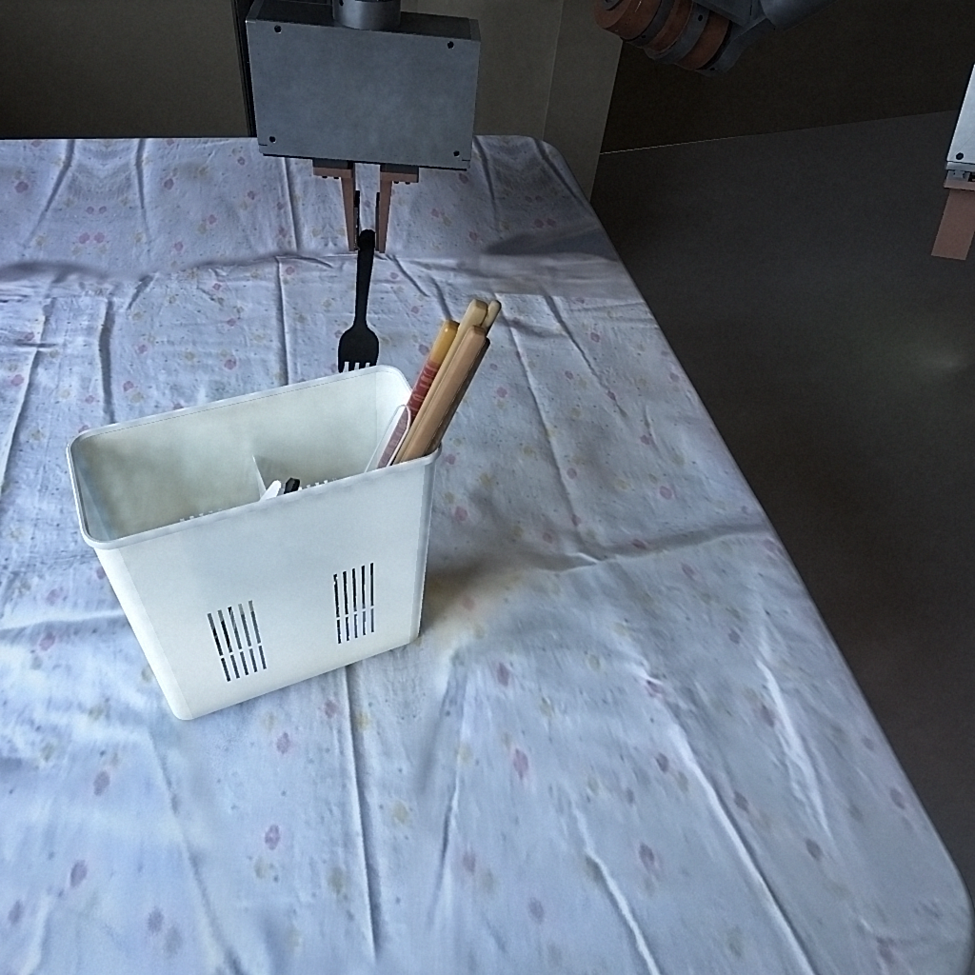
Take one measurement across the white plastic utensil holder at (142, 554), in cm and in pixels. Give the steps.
Actual size ≈ 14.1 cm
Opposite edges: (110, 580), (431, 509)
Size in pixels = sqrt((431 - 110)^2 + (580 - 509)^2) = 329 px
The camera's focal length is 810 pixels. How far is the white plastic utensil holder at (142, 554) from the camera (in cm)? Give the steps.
Depth = focal length * actual size / size in pixels = 810 * 14.1 / 329 = 34.7 cm
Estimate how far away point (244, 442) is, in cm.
38.8
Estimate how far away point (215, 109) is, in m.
1.96
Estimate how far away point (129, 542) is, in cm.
31.3
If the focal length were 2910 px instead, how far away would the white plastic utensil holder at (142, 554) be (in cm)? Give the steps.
Depth = focal length * actual size / size in pixels = 2910 * 14.1 / 329 = 124.7 cm
